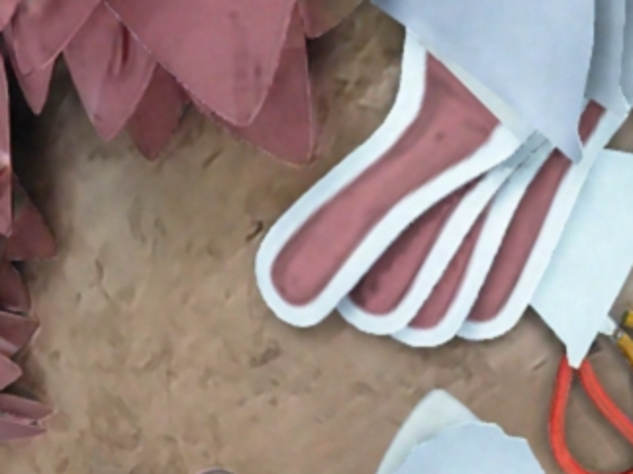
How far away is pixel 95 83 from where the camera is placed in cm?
21.8

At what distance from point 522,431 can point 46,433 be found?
1.173 feet

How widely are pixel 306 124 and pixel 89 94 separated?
113 mm

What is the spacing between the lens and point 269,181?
0.929 feet

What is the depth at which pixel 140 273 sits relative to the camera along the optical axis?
0.308 metres

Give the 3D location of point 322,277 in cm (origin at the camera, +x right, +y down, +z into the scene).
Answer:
(0.3, 2.1, 26.0)

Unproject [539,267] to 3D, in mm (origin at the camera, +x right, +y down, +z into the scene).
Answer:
(114, 15, 240)

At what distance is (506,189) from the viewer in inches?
9.08

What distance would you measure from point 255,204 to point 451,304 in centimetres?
12.2

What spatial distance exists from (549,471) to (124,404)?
0.289 m

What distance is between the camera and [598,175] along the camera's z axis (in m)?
0.236

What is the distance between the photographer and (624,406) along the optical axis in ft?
0.825

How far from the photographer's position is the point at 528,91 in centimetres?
19.8

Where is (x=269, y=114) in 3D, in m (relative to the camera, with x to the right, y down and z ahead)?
(-0.026, -0.064, 0.260)

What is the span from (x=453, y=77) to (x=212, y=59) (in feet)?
0.392

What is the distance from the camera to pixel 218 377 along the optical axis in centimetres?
30.5

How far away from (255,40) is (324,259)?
123mm

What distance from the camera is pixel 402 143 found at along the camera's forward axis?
242mm
